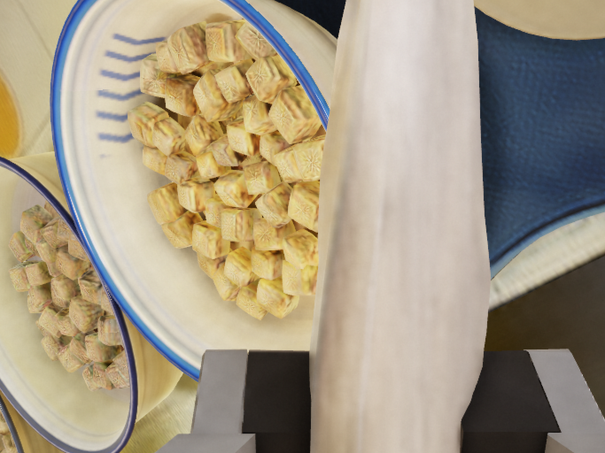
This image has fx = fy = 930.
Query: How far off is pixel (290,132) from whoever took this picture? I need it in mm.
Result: Approximately 367 mm.
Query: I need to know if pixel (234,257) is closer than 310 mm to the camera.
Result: No.
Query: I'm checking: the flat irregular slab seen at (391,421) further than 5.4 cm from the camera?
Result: Yes.
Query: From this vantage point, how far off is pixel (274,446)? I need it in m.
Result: Approximately 0.091 m.
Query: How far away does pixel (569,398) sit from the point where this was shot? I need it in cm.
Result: Approximately 9.5 cm.
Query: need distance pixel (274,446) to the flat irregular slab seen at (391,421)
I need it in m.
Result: Approximately 0.016 m.
